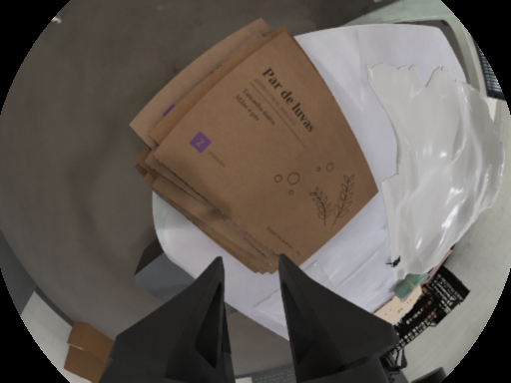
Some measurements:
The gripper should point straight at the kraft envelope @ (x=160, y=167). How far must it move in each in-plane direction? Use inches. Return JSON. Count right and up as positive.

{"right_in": -2.6, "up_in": 1.9}

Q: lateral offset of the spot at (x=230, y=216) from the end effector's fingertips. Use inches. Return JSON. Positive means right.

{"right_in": -0.6}

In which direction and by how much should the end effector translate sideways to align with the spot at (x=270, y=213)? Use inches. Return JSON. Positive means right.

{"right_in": 0.7}

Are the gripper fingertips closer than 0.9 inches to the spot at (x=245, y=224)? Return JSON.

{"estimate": false}

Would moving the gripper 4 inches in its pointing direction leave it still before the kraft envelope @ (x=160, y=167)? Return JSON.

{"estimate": false}

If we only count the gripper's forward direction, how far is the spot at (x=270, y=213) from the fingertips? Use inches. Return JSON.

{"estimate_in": 2.1}

